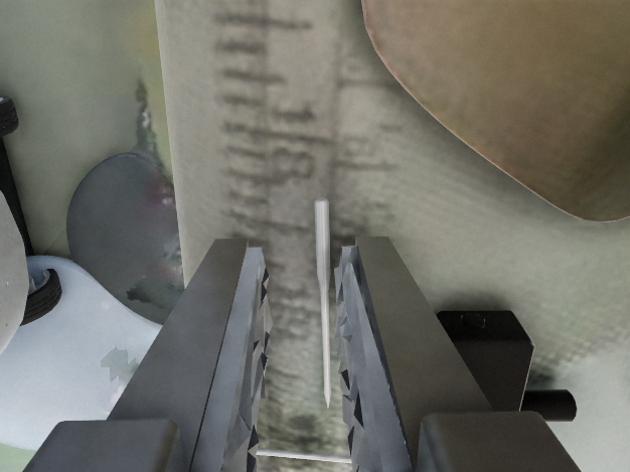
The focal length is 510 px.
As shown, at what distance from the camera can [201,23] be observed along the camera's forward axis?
0.068 m

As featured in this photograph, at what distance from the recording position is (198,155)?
77 mm

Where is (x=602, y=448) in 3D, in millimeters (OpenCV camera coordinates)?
(53, 39, 95)

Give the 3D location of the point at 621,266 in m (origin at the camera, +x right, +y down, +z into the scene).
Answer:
(0.047, 0.005, 0.078)

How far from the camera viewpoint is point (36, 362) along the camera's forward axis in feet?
3.041

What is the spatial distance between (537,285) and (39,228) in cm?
101.9

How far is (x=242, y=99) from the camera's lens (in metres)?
0.069

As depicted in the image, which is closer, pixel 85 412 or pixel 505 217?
pixel 505 217

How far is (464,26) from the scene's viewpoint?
0.051 m

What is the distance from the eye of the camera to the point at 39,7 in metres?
0.783

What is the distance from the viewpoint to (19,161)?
0.887 metres

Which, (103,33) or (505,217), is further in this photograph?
(103,33)

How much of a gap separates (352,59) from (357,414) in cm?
4.3

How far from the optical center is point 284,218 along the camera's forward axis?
0.075 meters

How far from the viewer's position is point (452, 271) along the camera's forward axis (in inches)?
3.09

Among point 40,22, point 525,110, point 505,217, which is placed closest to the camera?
point 525,110

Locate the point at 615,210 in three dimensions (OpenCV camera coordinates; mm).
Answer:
(38, -3, 65)

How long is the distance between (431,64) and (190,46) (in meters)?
0.034

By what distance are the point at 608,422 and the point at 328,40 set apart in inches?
3.24

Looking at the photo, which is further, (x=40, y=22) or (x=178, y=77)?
(x=40, y=22)

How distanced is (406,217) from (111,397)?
1.037m

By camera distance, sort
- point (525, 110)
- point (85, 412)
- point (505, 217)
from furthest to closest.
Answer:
point (85, 412) > point (505, 217) > point (525, 110)
